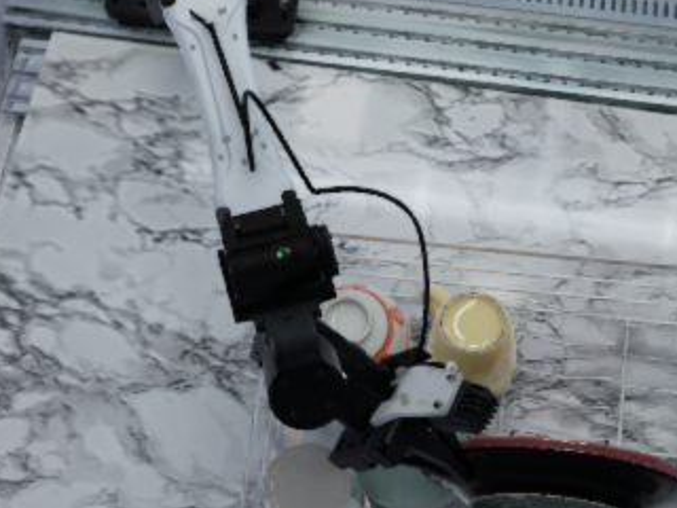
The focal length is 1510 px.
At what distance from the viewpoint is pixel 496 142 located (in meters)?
1.53

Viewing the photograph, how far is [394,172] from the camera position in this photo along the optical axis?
152.0cm

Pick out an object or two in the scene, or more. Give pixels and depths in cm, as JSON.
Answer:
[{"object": "black rimmed plate", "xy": [555, 500], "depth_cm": 120.8}]

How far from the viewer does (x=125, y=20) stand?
160.1cm

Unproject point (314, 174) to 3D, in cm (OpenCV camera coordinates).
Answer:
(-2.5, -8.0, 152.4)

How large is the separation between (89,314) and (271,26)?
0.35 meters

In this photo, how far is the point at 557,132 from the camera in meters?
1.53

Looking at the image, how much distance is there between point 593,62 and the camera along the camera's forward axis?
1.56m

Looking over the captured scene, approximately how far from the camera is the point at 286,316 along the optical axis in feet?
3.67

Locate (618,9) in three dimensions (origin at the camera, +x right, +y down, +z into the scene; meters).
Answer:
(0.291, -0.254, 1.582)

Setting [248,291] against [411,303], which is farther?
[411,303]

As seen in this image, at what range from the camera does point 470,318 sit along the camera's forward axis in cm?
131.7

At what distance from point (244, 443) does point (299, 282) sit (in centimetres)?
33.1

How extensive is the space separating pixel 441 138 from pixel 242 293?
1.515 feet

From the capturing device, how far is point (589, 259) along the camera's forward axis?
4.419 ft

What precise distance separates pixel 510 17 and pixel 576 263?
28.5 cm

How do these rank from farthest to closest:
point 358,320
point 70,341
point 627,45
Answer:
1. point 627,45
2. point 70,341
3. point 358,320
